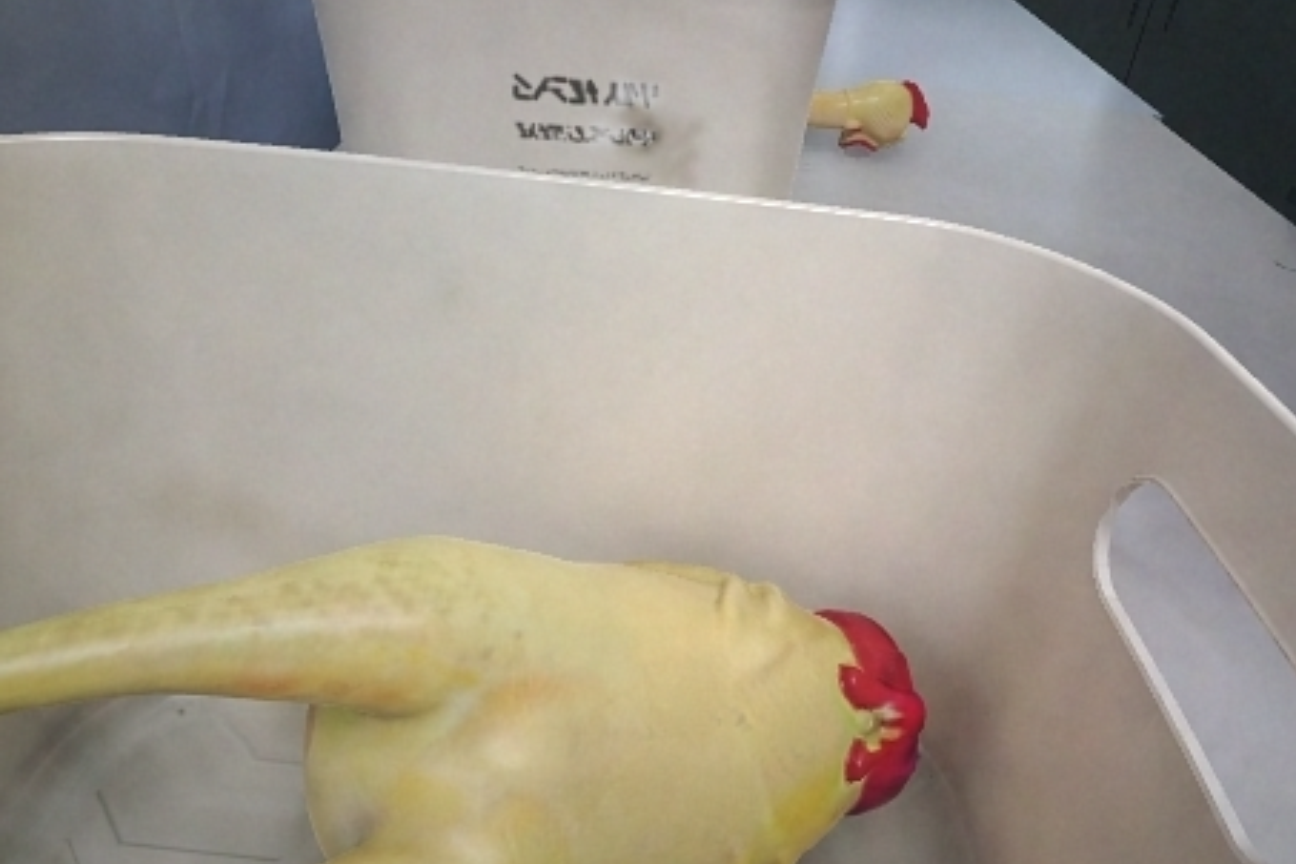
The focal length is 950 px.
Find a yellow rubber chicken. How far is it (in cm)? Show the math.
Position in the image: (885, 104)
Edges: (862, 86), (875, 151)
Size in pixels = √((875 − 862)² + (151 − 86)²) = 66 px
True size ≈ 5.1 cm
Depth = focal length × true size ÷ size in pixels = 950 × 5.1 ÷ 66 = 73.4 cm
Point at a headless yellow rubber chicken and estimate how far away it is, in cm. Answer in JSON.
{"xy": [610, 748], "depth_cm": 18.1}
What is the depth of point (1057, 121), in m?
0.919
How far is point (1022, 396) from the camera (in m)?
0.207
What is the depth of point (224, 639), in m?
0.148
